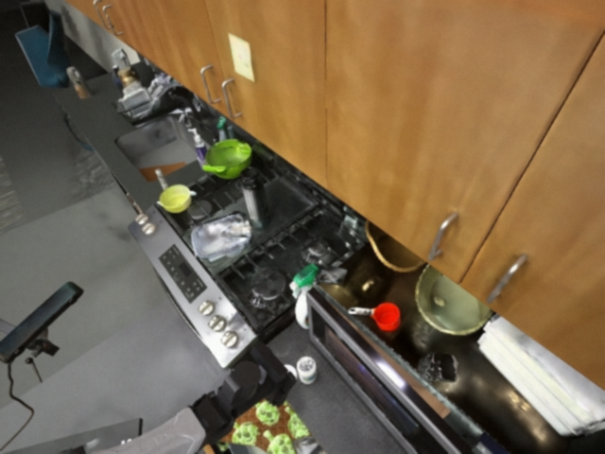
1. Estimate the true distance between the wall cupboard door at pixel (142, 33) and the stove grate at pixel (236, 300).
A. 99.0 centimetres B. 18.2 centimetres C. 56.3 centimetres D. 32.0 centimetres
A
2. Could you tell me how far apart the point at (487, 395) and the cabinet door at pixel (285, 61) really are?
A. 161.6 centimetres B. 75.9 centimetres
B
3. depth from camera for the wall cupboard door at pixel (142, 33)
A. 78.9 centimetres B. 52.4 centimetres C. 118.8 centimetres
C
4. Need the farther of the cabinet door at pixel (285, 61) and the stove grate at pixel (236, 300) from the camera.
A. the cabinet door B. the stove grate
B
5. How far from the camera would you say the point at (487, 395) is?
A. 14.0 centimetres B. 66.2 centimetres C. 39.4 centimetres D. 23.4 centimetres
B
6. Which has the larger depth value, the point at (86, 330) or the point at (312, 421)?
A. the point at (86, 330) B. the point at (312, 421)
A
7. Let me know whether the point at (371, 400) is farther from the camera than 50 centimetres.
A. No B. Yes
B
